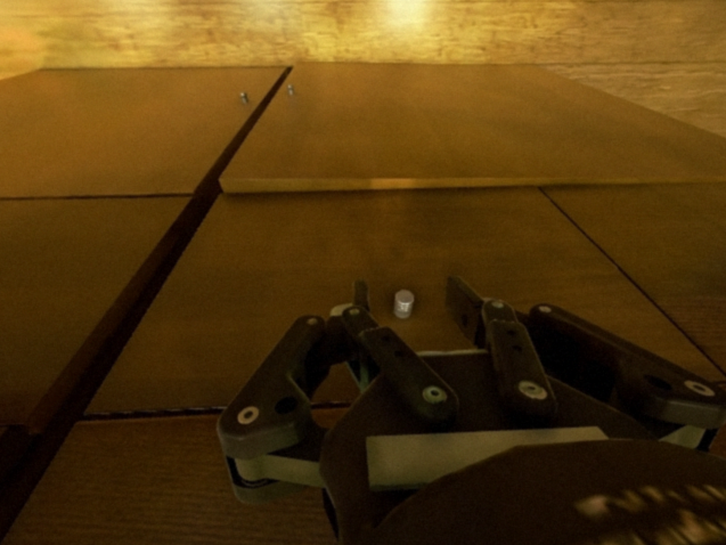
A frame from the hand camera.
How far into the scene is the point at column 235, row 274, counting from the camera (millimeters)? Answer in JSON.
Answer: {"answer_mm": 211}
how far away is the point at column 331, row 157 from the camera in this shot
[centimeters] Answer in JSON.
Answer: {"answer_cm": 32.8}
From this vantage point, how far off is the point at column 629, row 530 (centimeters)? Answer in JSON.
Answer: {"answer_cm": 2.7}
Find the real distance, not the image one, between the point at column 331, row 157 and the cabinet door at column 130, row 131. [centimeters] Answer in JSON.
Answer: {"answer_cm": 34.5}
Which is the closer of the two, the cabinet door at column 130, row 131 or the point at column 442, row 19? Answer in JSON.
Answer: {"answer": "cabinet door at column 130, row 131"}
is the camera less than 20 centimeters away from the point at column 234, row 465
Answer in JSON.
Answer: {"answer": true}
